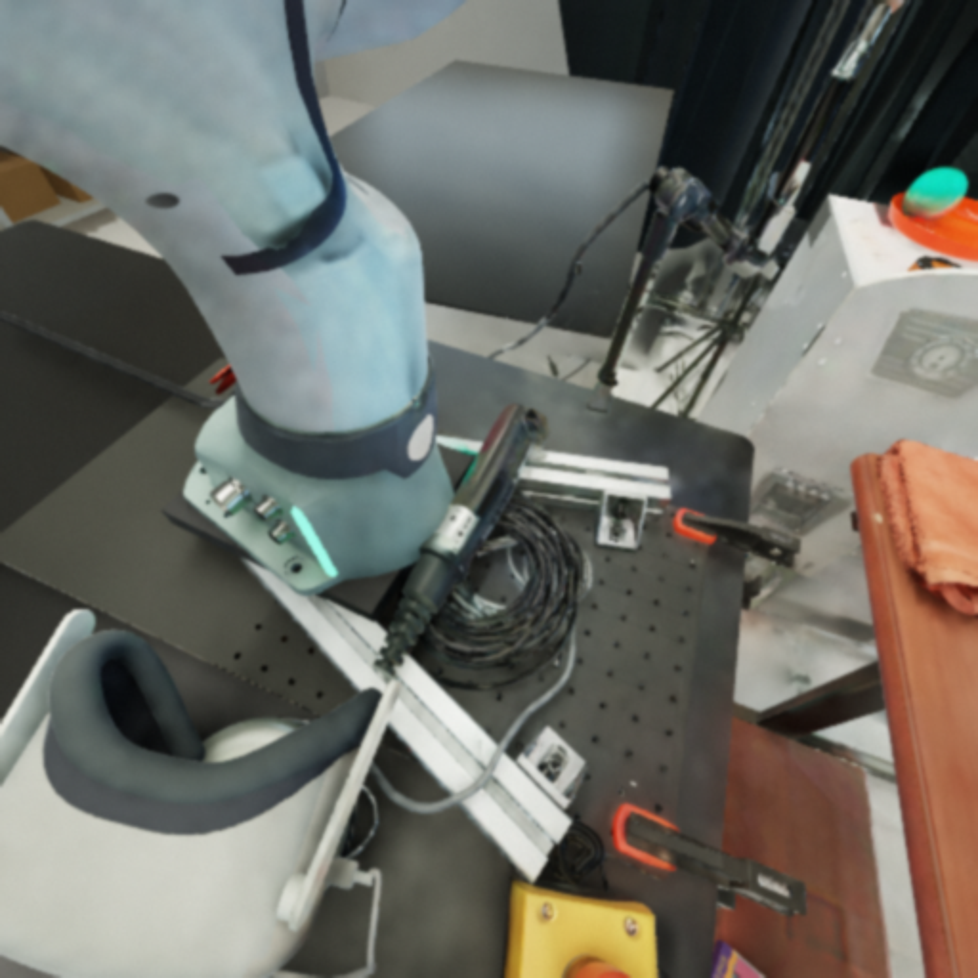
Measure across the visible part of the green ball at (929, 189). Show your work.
True size ≈ 6.4 cm
Endpoints: (917, 177), (951, 210)
Size in the image = sqrt((951 - 917)^2 + (210 - 177)^2) = 47 px
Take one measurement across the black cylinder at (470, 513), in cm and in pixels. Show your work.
True size ≈ 25.4 cm
Endpoints: (378, 670), (533, 408)
Size in the image = sqrt((533 - 378)^2 + (670 - 408)^2) = 304 px
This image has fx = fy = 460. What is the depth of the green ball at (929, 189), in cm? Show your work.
Distance = focal length * true size / size in the image = 460 * 6.4 / 47 = 62.6 cm
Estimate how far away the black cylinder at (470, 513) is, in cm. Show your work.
Distance = focal length * true size / size in the image = 460 * 25.4 / 304 = 38.4 cm
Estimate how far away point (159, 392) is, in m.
0.558
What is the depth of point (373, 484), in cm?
29.0
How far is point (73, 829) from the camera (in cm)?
19.8
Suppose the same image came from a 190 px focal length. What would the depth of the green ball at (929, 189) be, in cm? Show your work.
Distance = focal length * true size / size in the image = 190 * 6.4 / 47 = 25.9 cm
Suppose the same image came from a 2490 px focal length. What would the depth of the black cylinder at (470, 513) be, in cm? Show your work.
Distance = focal length * true size / size in the image = 2490 * 25.4 / 304 = 208.0 cm
